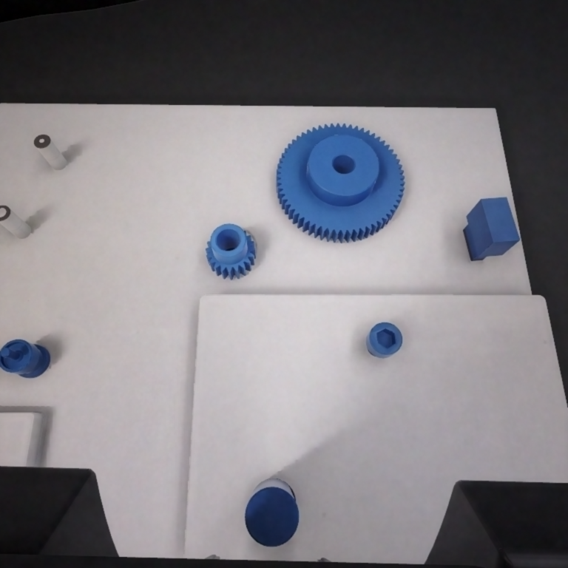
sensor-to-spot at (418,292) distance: 21 centimetres.
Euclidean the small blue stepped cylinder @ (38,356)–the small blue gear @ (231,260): 9 centimetres.
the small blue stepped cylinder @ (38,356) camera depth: 19 centimetres.
